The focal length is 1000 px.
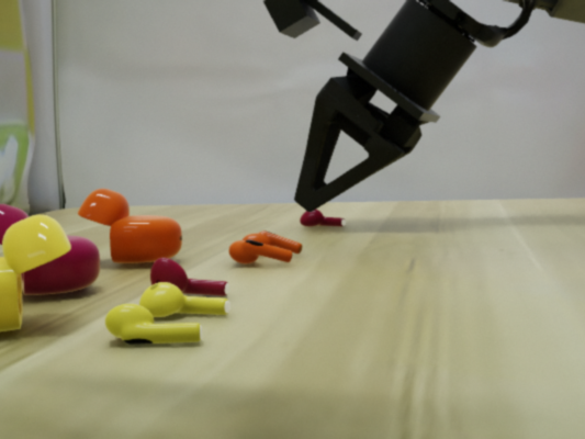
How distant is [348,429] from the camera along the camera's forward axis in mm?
227

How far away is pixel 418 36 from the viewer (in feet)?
2.13

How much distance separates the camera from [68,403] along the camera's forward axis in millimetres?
257

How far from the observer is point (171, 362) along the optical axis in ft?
0.98

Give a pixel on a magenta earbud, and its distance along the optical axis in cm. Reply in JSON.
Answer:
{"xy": [310, 217], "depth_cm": 70.8}

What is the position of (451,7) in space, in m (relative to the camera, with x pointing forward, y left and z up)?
(0.638, -0.102, 0.136)

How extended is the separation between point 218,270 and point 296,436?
28.0cm

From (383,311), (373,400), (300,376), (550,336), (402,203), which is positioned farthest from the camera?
(402,203)

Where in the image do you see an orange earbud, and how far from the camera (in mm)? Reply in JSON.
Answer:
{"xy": [242, 256], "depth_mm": 512}

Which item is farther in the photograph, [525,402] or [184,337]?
[184,337]

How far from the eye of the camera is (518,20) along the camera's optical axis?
0.67 m

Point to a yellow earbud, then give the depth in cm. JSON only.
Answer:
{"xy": [123, 325], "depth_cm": 32.4}

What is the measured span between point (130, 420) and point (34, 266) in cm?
11.9

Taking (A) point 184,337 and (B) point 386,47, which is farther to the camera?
(B) point 386,47

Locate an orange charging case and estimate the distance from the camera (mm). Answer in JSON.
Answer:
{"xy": [143, 237], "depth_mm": 519}

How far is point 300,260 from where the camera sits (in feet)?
1.74

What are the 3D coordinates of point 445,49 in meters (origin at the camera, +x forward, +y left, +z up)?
(0.649, -0.099, 0.110)

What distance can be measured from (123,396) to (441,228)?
0.44 m

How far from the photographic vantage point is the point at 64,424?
238mm

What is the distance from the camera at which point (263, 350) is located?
1.025 feet
